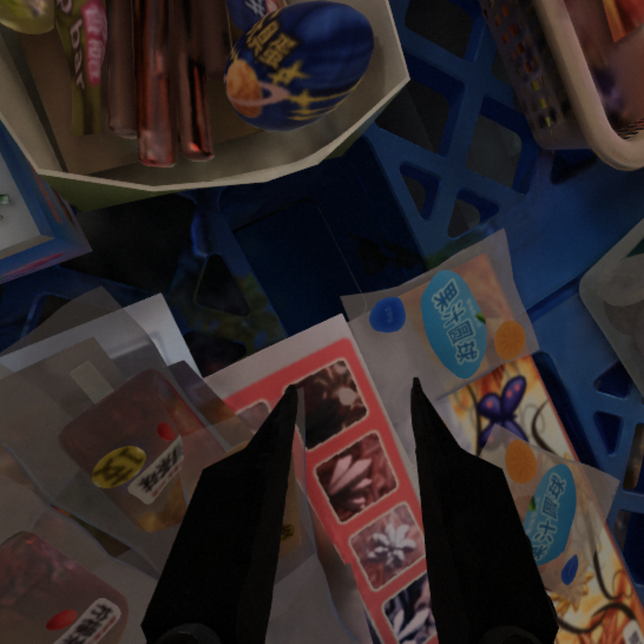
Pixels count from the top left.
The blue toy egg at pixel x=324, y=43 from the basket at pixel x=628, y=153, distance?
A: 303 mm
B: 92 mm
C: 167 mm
C
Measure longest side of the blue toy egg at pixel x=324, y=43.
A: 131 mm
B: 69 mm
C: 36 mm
B
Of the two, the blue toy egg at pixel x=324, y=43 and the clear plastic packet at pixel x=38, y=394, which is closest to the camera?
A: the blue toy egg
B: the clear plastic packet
B
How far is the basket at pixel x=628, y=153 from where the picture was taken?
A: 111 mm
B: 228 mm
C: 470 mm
B
